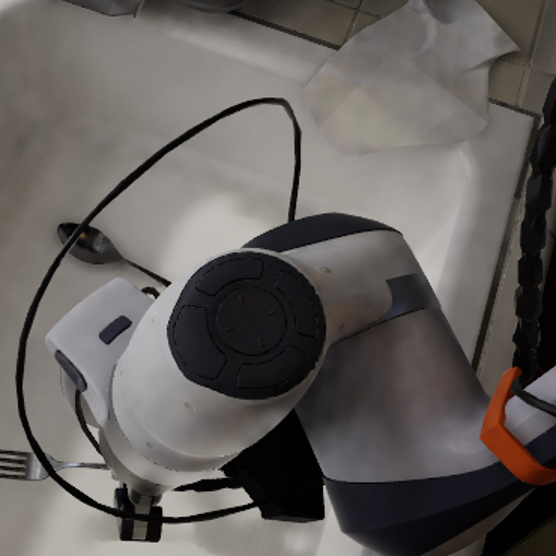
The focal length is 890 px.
I'm wondering whether the paper towel located at column 361, row 110 is less wide than 85 mm. True or false?
false

Of the silver fork located at column 36, row 474 and the silver utensil located at column 95, row 254, which lies nearer to the camera?
silver fork

Depth to the paper towel located at column 361, row 110, please. Answer in millimetres. Digits only.
737

